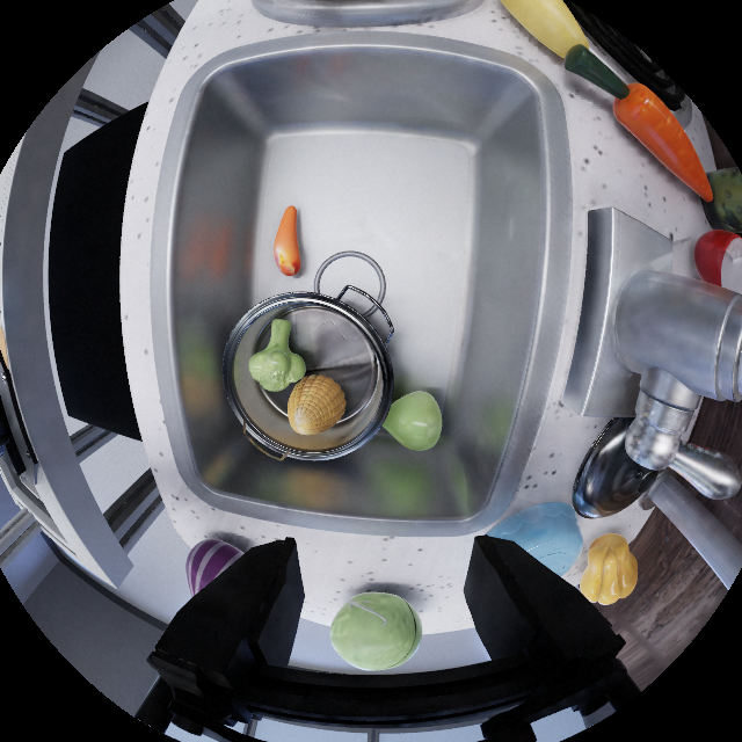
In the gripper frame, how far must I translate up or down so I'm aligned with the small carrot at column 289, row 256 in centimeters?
up: 11.9 centimeters
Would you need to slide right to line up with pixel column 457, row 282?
yes
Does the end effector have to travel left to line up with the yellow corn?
yes
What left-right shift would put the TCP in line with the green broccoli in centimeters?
left: 5.5 centimeters
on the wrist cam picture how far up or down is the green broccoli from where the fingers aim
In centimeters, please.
up: 5.5 centimeters
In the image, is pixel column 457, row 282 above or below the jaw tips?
above
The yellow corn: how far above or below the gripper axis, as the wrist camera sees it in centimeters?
up: 3.6 centimeters
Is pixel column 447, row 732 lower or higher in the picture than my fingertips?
lower
